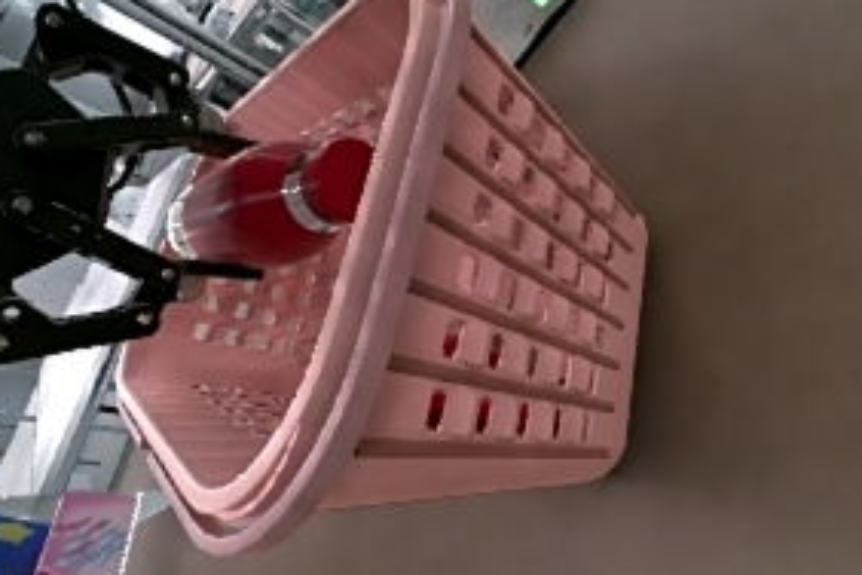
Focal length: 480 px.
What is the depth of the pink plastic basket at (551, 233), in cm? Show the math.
Physical size ≈ 19.8 cm
Opposite edges: (156, 475), (586, 154)
Size in the image = sqrt((586 - 156)^2 + (475 - 154)^2) = 537 px
Depth = focal length * physical size / size in the image = 480 * 19.8 / 537 = 17.7 cm
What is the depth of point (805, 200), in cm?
20.0
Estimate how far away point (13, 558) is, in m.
0.490
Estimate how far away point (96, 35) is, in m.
0.199
